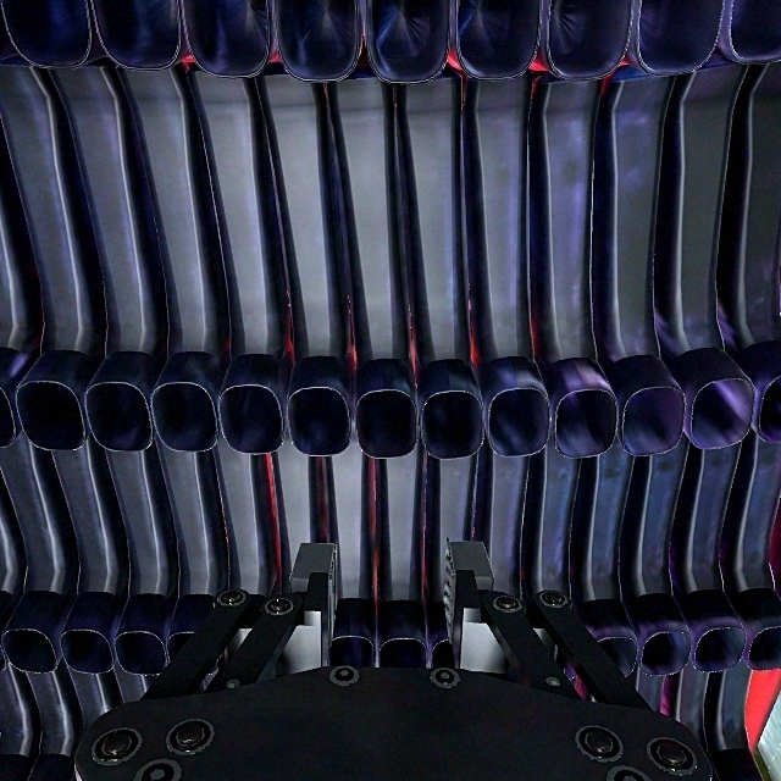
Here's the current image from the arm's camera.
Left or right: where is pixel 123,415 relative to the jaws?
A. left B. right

A

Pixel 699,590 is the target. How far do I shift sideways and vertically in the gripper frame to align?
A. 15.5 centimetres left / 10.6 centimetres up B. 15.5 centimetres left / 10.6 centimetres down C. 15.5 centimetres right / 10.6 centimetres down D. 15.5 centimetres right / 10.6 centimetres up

C

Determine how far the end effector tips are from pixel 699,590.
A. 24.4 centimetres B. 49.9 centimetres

A

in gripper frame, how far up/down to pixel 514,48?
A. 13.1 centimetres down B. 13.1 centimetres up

B

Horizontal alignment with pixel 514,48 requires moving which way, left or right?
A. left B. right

B

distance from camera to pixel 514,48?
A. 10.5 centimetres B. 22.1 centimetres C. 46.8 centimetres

B

